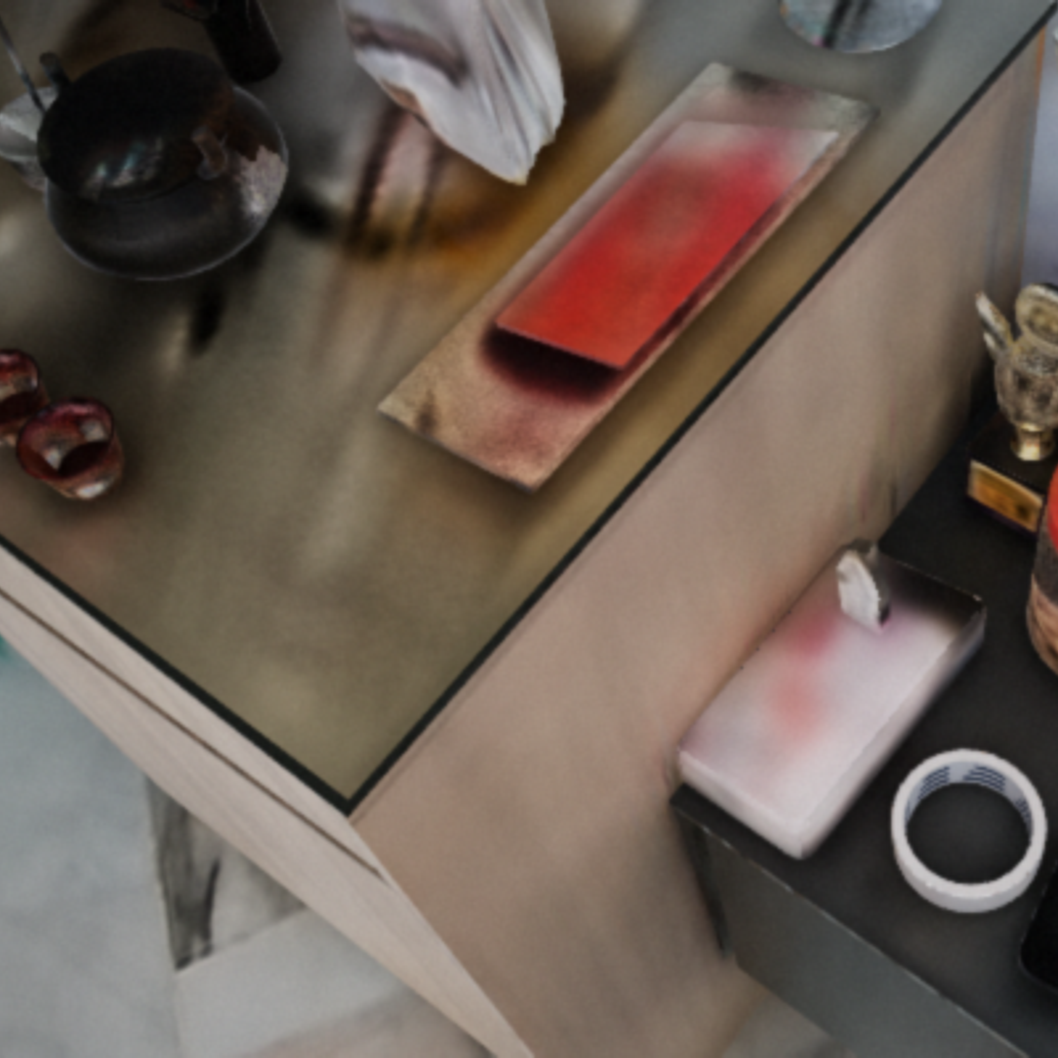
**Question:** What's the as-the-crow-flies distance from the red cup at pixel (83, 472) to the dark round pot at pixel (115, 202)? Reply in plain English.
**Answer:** Looks like 155 millimeters.

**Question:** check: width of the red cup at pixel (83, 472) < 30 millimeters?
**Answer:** No

